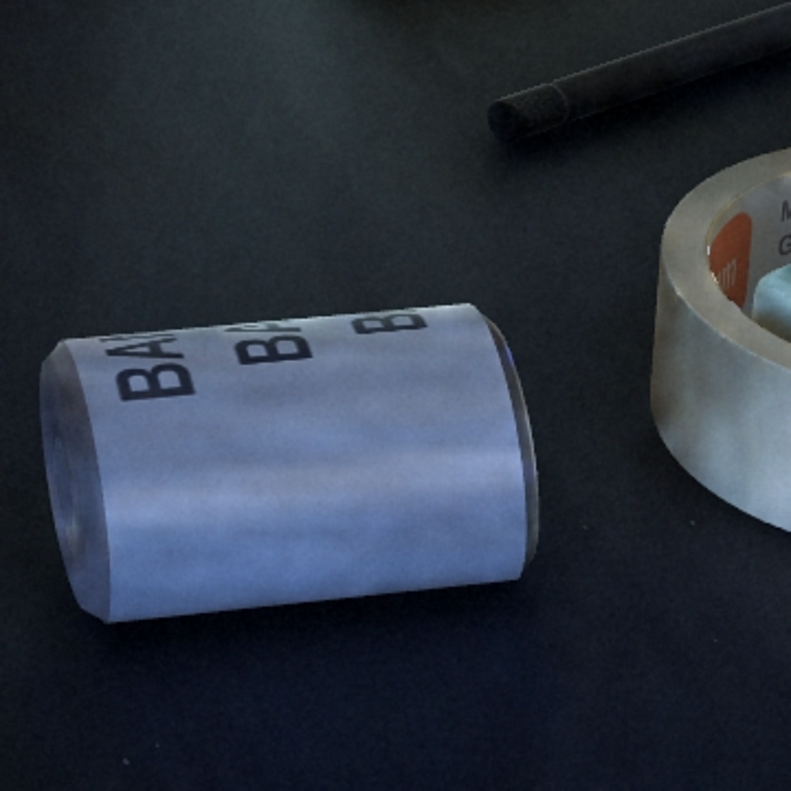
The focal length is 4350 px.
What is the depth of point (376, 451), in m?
0.696
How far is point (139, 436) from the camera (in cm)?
68.9
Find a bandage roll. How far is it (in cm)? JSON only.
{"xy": [400, 477], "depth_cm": 69.7}
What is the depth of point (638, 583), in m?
0.729
